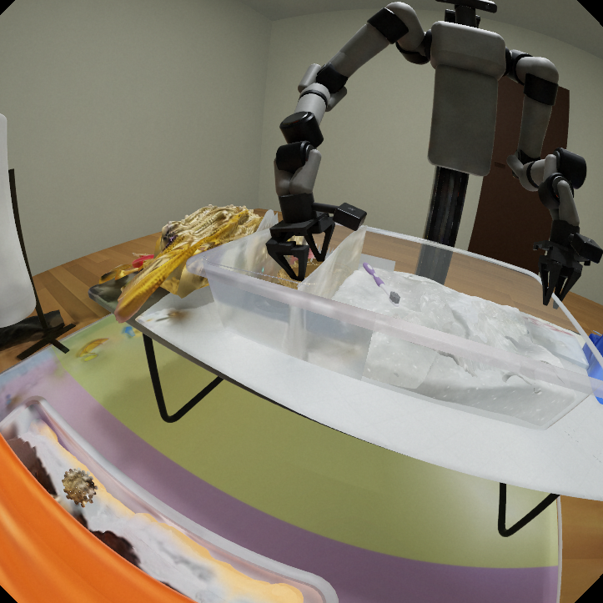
Q: How far is it from the spot at (283, 356) over to the clear plastic box at (245, 293), in cm?
A: 9.2 centimetres
Q: the depth at the clear plastic box at (245, 293), in cm?
A: 31.3 centimetres
Q: What's the depth of the spot at (351, 213) in this frame, in cm?
A: 39.7 centimetres
Q: Tell me whether the spot at (413, 53) is closer to the camera than the spot at (283, 356). Yes or no?
A: no
Q: does the spot at (406, 435) sit closer to the lens than the spot at (484, 86) does
Yes or no?
A: yes
